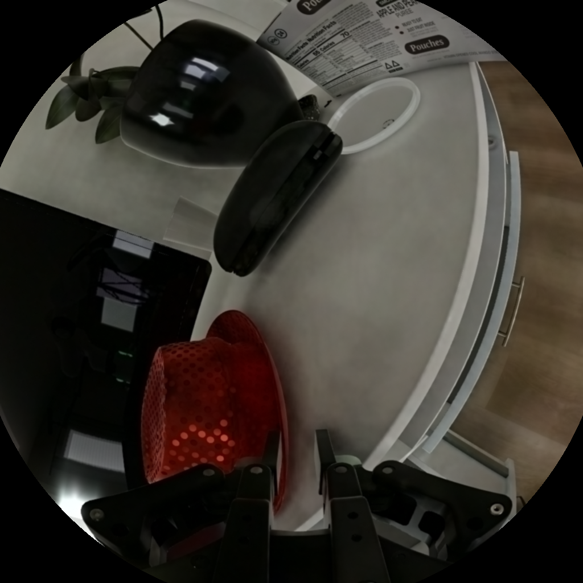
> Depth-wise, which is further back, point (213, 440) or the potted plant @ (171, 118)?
the potted plant @ (171, 118)
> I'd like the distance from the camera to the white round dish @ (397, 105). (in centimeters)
12.8 centimeters
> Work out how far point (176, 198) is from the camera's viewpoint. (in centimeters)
42.0 centimeters
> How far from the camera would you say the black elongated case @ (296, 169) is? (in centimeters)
15.0 centimeters
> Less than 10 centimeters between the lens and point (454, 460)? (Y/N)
N
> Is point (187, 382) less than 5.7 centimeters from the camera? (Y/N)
N
